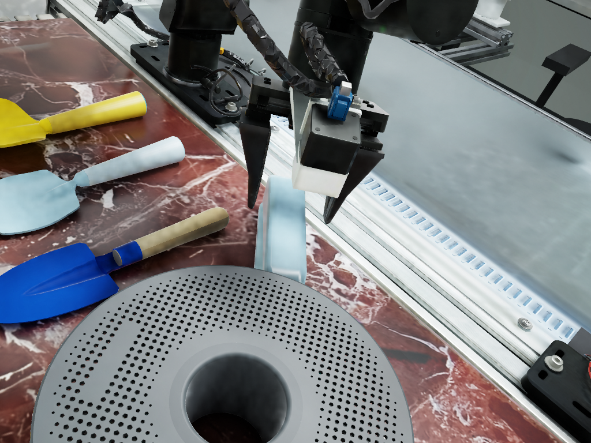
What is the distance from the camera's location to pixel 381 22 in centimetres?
30.6

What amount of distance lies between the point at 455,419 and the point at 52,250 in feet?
1.11

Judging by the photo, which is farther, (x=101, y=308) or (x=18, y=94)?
(x=18, y=94)

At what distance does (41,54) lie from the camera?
25.21 inches

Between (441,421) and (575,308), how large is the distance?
0.22 metres

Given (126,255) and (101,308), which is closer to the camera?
(101,308)

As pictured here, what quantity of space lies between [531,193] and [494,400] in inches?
13.60

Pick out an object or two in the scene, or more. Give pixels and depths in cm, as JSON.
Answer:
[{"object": "grey round spool", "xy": [311, 404], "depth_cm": 28.0}, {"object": "yellow shovel", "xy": [13, 120], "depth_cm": 50.1}, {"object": "blue trowel", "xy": [49, 285], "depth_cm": 37.6}, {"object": "light blue shovel", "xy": [40, 192], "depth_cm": 44.9}]

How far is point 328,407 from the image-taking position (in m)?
0.28

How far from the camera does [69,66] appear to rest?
63.3 centimetres

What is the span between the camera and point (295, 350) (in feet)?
1.00

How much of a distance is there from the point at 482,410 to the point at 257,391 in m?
0.19

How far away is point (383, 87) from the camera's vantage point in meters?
0.80

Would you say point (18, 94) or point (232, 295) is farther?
point (18, 94)

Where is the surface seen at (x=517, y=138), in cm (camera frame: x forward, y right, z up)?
(77.2, 33.9, 12.6)

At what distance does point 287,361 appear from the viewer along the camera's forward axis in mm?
298

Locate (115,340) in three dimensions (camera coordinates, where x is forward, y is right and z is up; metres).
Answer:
(0.282, -0.100, -0.066)

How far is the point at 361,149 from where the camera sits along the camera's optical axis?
37.3cm
